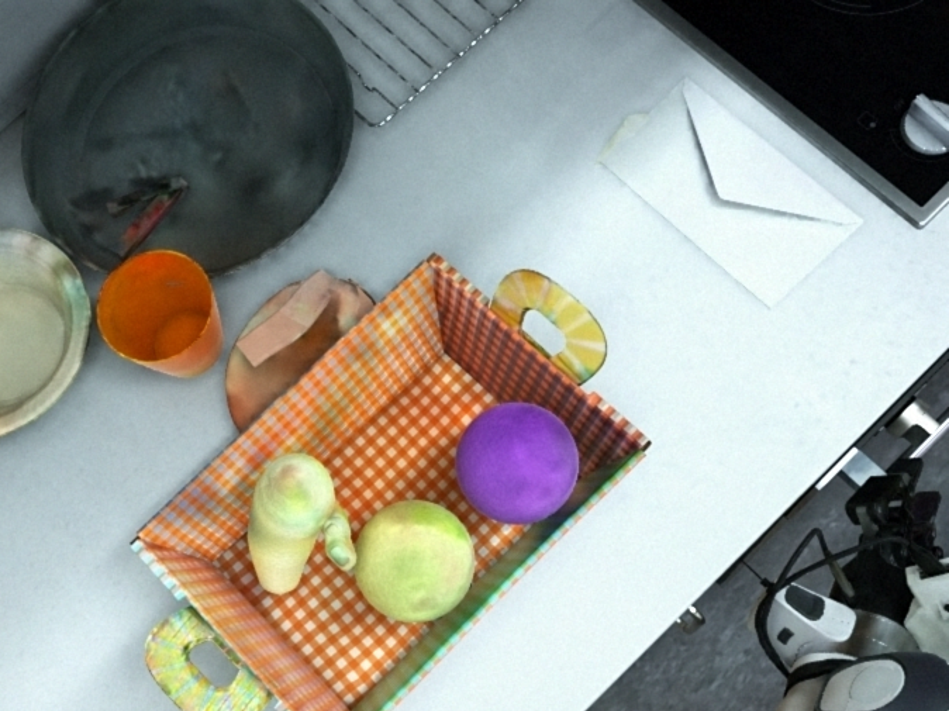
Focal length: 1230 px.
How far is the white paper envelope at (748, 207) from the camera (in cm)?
88.5
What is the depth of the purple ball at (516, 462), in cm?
73.0
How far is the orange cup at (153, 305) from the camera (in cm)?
81.0
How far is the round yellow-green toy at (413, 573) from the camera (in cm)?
73.2
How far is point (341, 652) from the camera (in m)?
0.798
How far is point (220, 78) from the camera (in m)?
0.937
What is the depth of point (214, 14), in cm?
93.9
